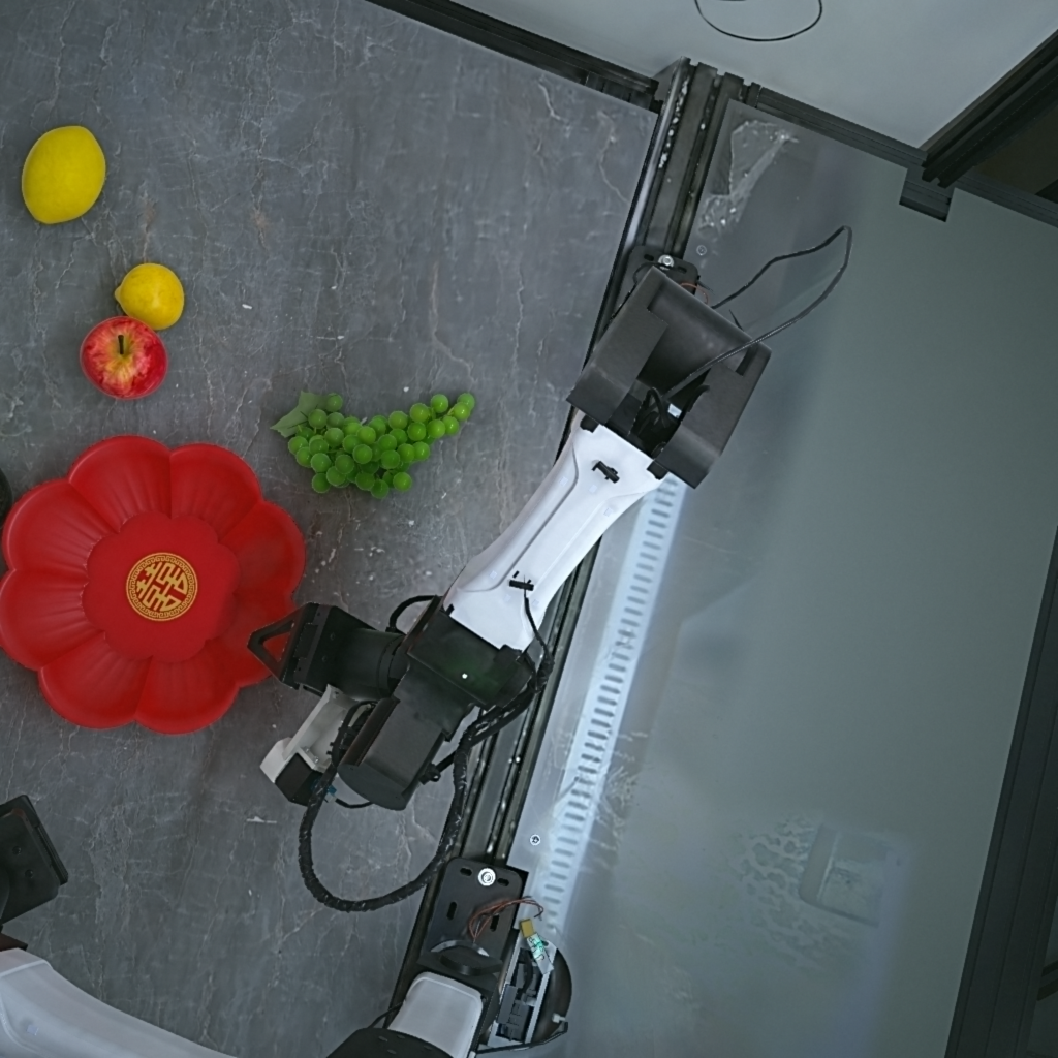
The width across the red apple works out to 2.8 in.
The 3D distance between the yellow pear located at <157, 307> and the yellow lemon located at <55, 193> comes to 5.0 in.
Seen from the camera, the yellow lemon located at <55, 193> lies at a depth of 35.2 in.
